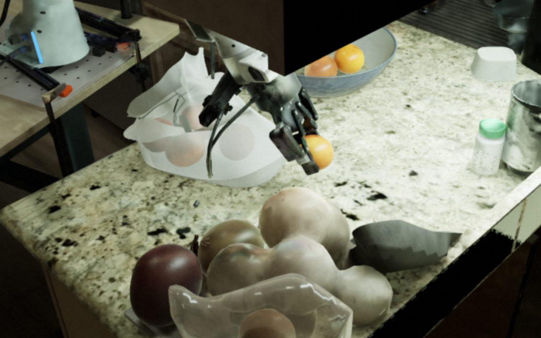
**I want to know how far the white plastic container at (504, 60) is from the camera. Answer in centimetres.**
138.4 cm

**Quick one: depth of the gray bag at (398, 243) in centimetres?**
75.6 cm

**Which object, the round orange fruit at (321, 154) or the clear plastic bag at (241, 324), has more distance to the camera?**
the round orange fruit

